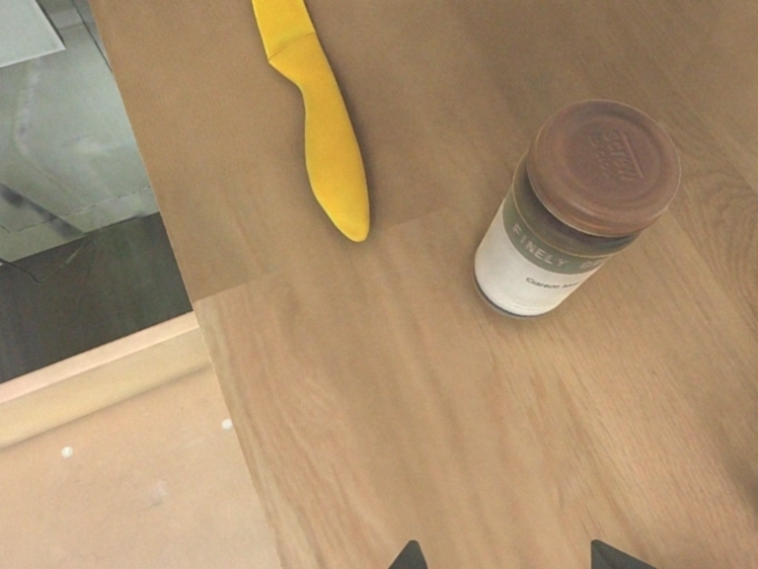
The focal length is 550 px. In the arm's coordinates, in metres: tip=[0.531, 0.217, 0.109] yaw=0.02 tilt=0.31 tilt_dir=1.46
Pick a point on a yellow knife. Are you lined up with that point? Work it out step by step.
Yellow knife: pixel (330, 160)
Where the gripper would land: (441, 542)
Gap right in the image ≈ -0.053 m
Gap up in the image ≈ 0.178 m
Image right, in the arm's axes = (cos(yaw), sin(yaw)) = (cos(0.02), sin(0.02)) = (1.000, 0.020)
Image up, in the arm's axes = (-sin(yaw), cos(yaw)) = (-0.020, 1.000)
Move = gap right × image right + gap up × image up = -0.053 × (1.000, 0.020) + 0.178 × (-0.020, 1.000) = (-0.057, 0.177) m
Target = tip + move = (0.531, 0.217) + (-0.057, 0.177) = (0.474, 0.394) m
Distance to move = √((-0.057)² + 0.177²) = 0.186 m
Lined up (within 0.02 m)? 0.186 ≥ 0.02, so no
